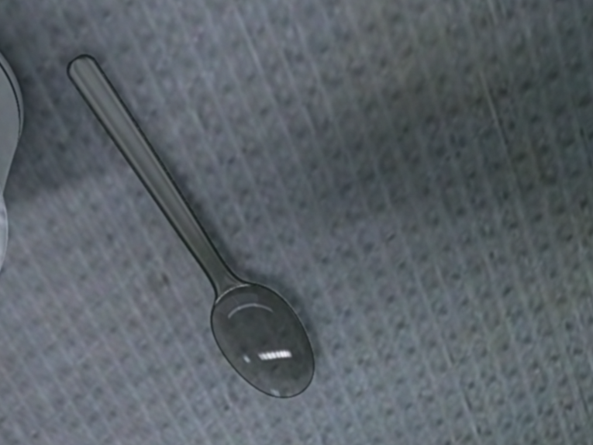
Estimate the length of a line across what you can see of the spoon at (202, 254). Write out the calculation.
Real size ≈ 13.5 cm
Edges: (67, 65), (301, 392)
Apparent size = sqrt((301 - 67)^2 + (392 - 65)^2) = 402 px
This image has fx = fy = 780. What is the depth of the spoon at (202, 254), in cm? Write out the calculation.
Distance = focal length * real size / apparent size = 780 * 13.5 / 402 = 26.2 cm
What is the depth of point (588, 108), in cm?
24.4
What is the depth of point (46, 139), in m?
0.248
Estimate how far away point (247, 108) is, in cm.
24.4
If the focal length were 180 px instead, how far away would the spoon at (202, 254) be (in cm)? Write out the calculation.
Distance = focal length * real size / apparent size = 180 * 13.5 / 402 = 6.0 cm
